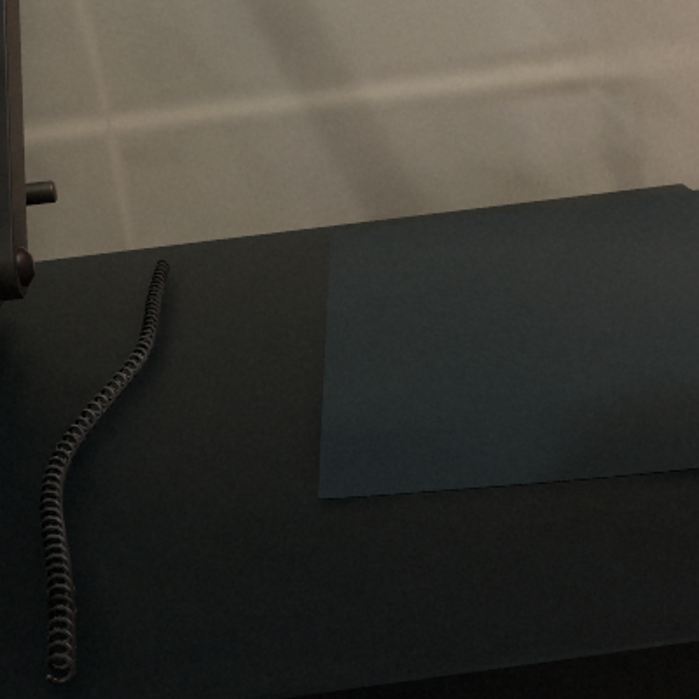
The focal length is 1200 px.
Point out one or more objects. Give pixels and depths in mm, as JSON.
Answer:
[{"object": "black spiral binding coil", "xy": [121, 387], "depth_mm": 453}, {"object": "dark grey cover sheet", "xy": [670, 285], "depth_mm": 513}]

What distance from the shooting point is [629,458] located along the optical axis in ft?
1.213

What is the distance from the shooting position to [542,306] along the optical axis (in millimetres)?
504

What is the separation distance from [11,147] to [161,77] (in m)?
0.181

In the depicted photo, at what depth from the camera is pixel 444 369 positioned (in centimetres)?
45.0

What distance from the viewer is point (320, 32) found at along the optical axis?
0.637 meters

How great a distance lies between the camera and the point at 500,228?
0.617m

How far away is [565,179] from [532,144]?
0.093ft

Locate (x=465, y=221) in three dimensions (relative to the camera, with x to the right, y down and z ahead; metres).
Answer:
(0.061, -0.067, 0.634)

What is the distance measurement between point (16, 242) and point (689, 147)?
392 millimetres

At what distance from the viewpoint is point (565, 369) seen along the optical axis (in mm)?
439

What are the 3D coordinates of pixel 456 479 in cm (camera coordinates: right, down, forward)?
(3.3, 4.0, 36.8)

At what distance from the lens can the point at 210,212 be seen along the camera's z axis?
66.5 cm

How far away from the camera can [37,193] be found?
1.727 ft
